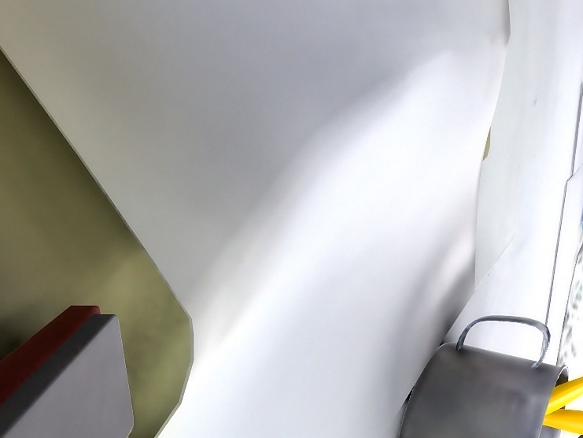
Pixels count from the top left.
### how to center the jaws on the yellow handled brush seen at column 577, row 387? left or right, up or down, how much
Move the gripper 164 mm right and 211 mm down.

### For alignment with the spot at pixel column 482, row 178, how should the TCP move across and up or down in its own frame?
The sideways and vertical offset from the gripper's axis to the spot at pixel column 482, row 178 is 98 mm right and 63 mm down.

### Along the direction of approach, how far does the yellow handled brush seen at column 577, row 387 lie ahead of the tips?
The yellow handled brush seen at column 577, row 387: 288 mm.

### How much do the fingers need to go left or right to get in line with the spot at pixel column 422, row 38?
It's 26 mm right.

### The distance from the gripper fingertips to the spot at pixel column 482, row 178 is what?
384 mm from the fingertips.

